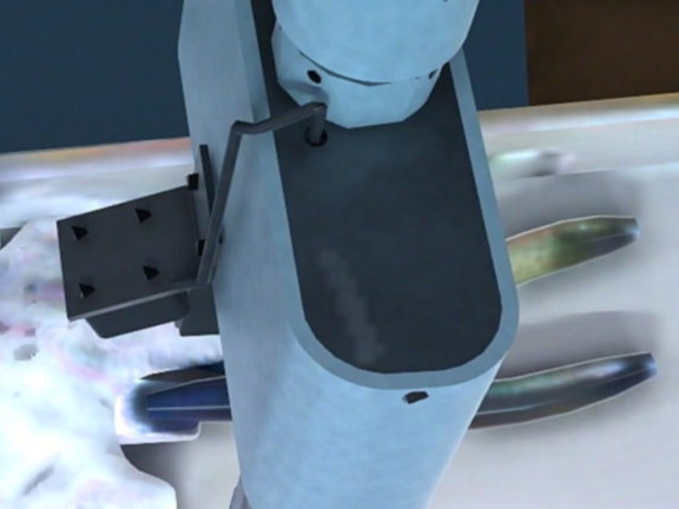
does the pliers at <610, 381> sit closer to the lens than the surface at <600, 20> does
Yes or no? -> yes
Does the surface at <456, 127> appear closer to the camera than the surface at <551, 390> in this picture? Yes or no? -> yes
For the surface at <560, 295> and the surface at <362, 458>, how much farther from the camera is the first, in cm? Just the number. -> 24.8
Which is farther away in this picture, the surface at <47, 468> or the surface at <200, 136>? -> surface at <47, 468>
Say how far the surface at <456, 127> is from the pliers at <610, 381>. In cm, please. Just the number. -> 22.9
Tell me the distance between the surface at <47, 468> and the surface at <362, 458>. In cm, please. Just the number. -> 21.9
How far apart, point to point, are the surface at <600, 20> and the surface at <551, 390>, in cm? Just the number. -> 25.7
